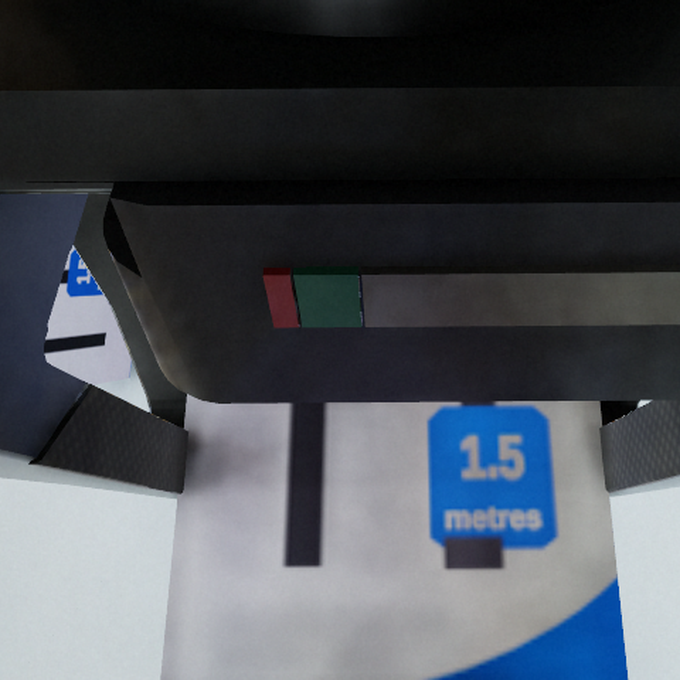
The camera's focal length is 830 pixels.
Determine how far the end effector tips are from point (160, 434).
0.047 metres
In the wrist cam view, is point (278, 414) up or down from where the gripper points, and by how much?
up 0.017 metres
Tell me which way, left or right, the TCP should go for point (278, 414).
left
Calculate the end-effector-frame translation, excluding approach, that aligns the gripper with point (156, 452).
left 0.031 metres, up 0.021 metres
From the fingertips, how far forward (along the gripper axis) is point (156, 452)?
0.025 metres
